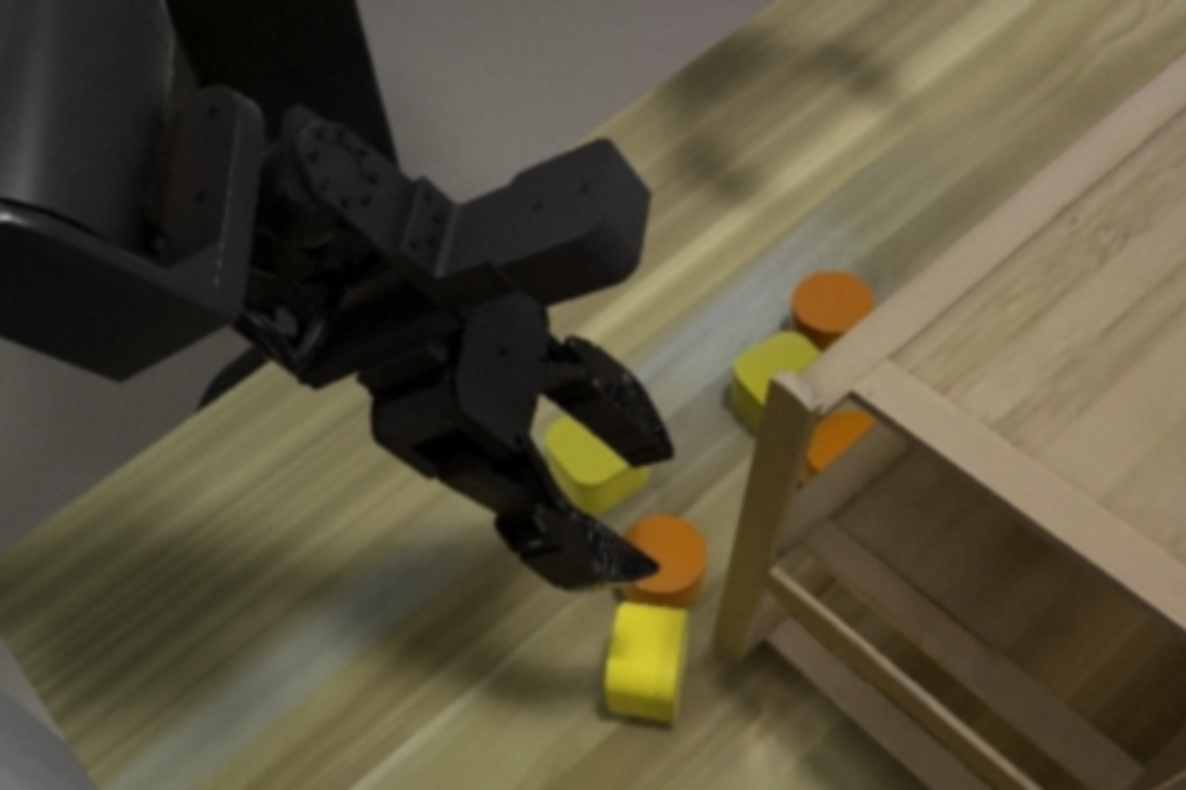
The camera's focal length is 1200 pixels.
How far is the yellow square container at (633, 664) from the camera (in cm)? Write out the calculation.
Actual span ≈ 6.2 cm
Endpoints: (628, 713), (641, 604)
Span in pixels = sqrt((641 - 628)^2 + (713 - 604)^2) = 110 px
Depth = focal length * actual span / span in pixels = 1200 * 6.2 / 110 = 67.6 cm
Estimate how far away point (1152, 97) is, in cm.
51.4
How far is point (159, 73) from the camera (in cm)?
41.1
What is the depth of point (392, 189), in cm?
45.2
